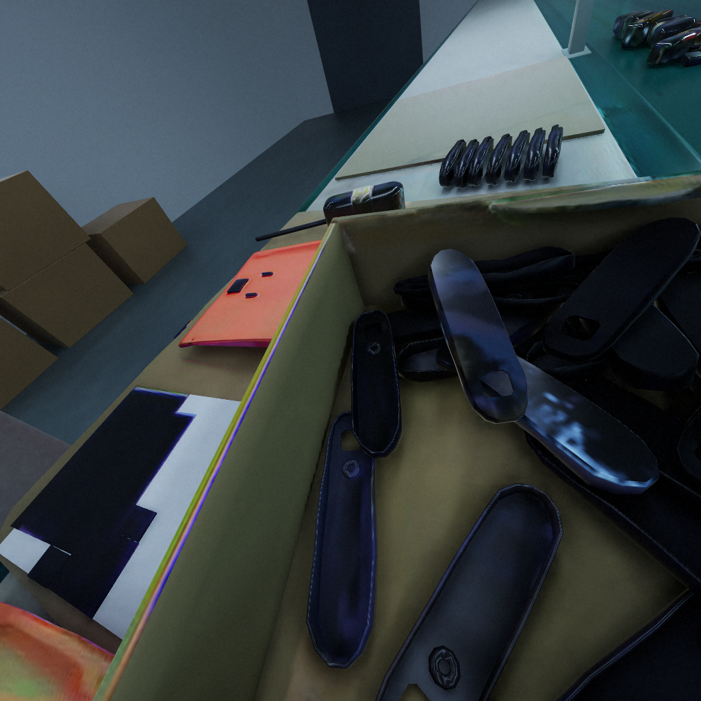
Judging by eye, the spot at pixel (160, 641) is 3.0 in from the camera.
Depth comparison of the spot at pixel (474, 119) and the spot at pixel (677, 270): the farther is the spot at pixel (474, 119).
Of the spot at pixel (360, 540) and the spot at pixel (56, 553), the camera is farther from the spot at pixel (56, 553).
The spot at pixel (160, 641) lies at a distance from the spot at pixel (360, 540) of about 3.3 in.
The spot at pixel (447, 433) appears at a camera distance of 6.5 in.
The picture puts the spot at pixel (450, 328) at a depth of 6.0 in.
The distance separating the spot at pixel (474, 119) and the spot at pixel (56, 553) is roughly 28.7 in.
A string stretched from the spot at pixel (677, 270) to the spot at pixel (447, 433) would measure 5.2 in.
